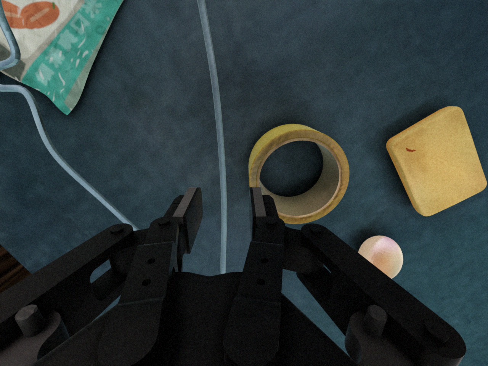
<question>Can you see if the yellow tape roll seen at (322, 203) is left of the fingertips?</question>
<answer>Nope.</answer>
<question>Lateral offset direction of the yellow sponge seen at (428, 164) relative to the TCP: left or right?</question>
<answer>Right.</answer>
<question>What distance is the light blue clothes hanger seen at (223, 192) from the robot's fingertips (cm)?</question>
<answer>3.1 centimetres.</answer>
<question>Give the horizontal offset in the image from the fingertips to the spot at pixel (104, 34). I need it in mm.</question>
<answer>129 millimetres to the left.</answer>
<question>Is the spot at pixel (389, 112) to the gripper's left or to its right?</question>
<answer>Right.</answer>
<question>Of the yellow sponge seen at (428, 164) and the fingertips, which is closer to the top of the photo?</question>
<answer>The yellow sponge seen at (428, 164).</answer>
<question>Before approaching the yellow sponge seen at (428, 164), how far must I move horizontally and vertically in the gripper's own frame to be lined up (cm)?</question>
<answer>21.4 centimetres to the right, then 1.5 centimetres down.</answer>
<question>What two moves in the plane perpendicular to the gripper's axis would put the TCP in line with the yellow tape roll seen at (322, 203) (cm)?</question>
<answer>9.7 centimetres to the right, then 5.2 centimetres down.</answer>
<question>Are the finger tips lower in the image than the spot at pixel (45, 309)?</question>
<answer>Nope.</answer>
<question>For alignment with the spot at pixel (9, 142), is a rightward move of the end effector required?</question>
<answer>Nope.</answer>
